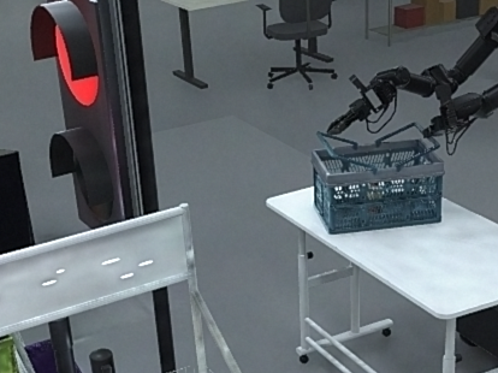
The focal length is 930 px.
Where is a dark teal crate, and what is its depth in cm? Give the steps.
Pixel: (410, 211)
Endpoints: (314, 184), (444, 171)
Size in the image = sqrt((444 - 314)^2 + (184 - 171)^2) = 131 px
Physical size ≈ 50.5 cm
Distance from the camera = focal length * physical size / size in the image = 930 * 50.5 / 131 = 358.5 cm
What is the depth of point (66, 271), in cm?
213.2
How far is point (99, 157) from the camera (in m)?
2.53
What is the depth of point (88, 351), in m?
4.40
